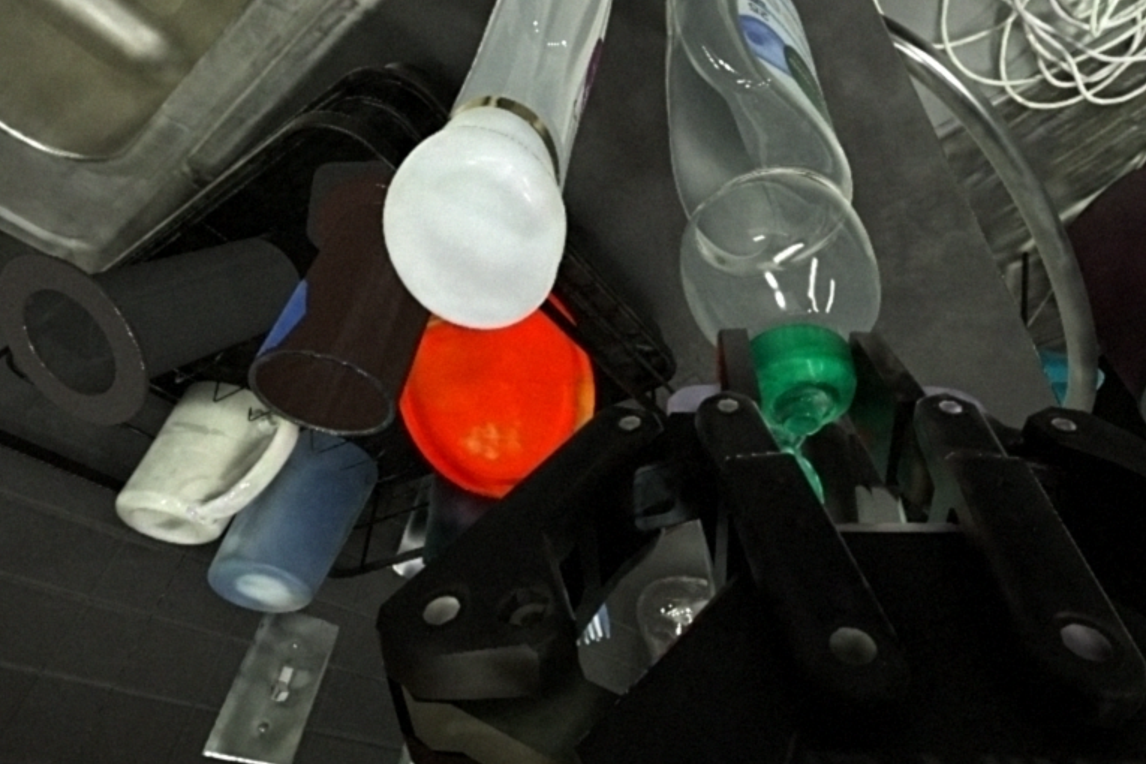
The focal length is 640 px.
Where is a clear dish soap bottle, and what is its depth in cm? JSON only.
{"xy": [811, 253], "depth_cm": 16.1}
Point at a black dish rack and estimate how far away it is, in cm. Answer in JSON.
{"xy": [279, 143], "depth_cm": 25.7}
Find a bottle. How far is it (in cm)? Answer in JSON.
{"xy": [484, 243], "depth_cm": 17.6}
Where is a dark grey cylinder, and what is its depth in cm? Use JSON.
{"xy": [241, 294], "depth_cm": 34.3}
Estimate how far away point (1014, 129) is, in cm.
130.8
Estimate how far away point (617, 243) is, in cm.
45.1
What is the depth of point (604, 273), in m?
0.434
